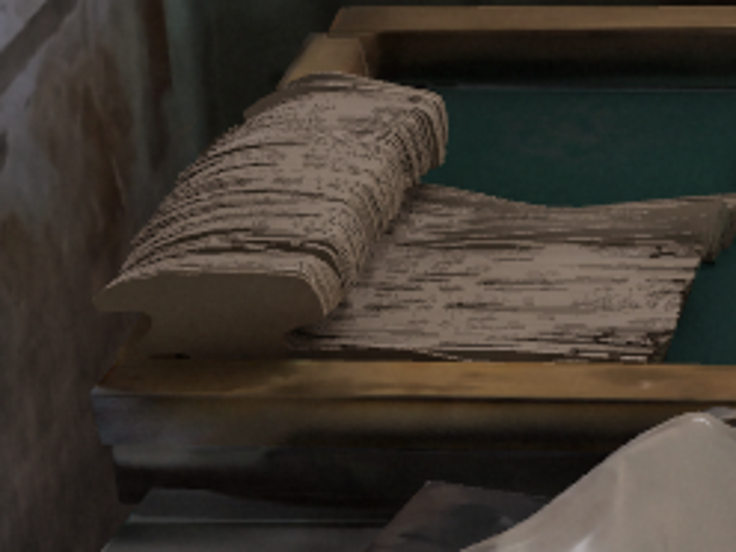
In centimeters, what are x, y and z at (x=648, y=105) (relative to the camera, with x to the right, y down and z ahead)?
(14.1, -8.6, 298.7)

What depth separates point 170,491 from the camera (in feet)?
8.98

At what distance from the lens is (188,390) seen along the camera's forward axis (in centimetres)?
271.4

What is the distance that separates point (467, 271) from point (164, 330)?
0.503 feet

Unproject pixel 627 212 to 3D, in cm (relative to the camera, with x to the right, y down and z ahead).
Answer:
(12.5, -3.1, 284.7)

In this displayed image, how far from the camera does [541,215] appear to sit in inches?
112.21

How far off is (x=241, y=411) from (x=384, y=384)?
6.7 cm

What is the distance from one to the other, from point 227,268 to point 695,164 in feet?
1.03

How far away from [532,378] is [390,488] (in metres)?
0.09

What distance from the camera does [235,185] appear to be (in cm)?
279.6

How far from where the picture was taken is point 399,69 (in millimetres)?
3038

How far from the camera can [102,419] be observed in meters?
2.73

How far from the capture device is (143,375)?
107.54 inches

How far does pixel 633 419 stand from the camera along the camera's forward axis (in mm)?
2660

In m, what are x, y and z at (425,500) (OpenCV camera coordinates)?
(0.024, 0.095, 2.505)

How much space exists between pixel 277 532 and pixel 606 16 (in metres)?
0.44

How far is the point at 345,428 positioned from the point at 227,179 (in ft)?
0.54

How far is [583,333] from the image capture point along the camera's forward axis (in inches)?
107.11
